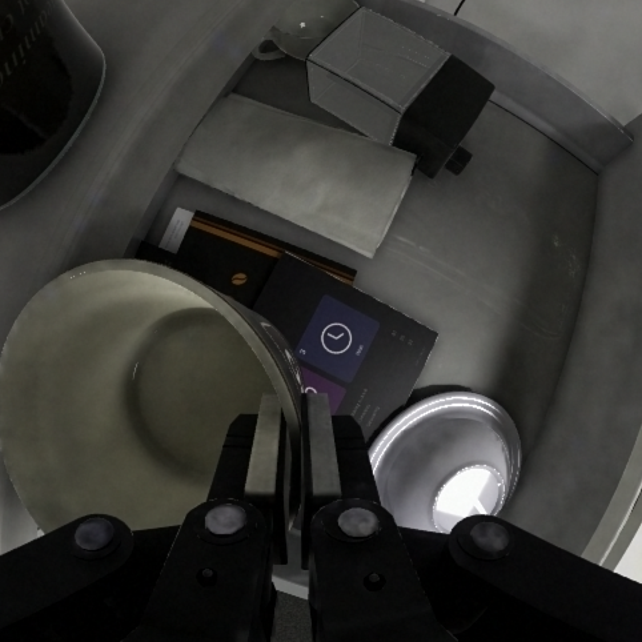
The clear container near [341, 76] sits 23.1 cm from the camera.
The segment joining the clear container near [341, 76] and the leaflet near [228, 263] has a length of 18.1 cm.
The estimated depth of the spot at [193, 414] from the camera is 14.5 cm.
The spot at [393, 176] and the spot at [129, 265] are 24.7 cm apart.
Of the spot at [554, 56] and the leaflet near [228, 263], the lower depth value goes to the leaflet near [228, 263].
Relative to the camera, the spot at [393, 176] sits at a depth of 26.8 cm.
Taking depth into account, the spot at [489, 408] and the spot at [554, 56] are 102.8 cm apart.
